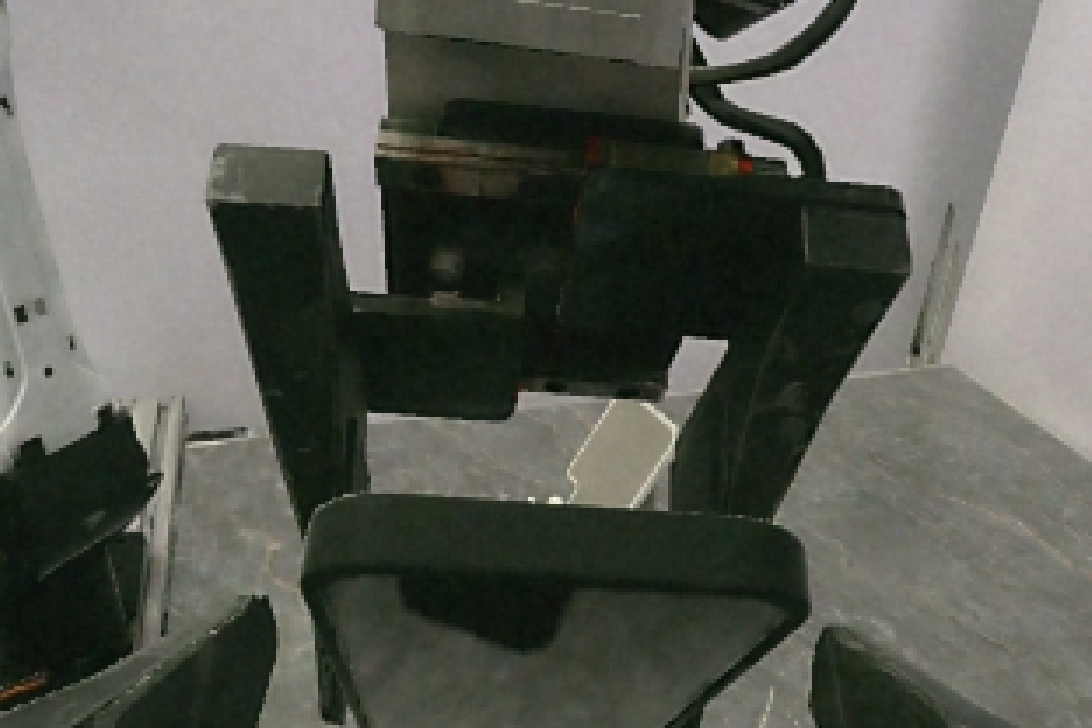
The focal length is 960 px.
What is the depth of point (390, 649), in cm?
16.7
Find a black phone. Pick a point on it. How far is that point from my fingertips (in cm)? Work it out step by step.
Where the fingertips would meet: pixel (537, 600), depth ≈ 14.0 cm
Black phone: pixel (404, 610), depth ≈ 14.6 cm
Ahead = object depth - fingertip depth = 14.6 - 14.0 = 0.6 cm
Right of the fingertips ≈ -2.0 cm
Down from the fingertips ≈ 0.3 cm
Total distance = √(ahead² + right² + down²) = √(0.6² + (-2.0)² + 0.3²) = 2.1 cm
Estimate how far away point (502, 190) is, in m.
0.184
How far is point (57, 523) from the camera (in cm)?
44.4
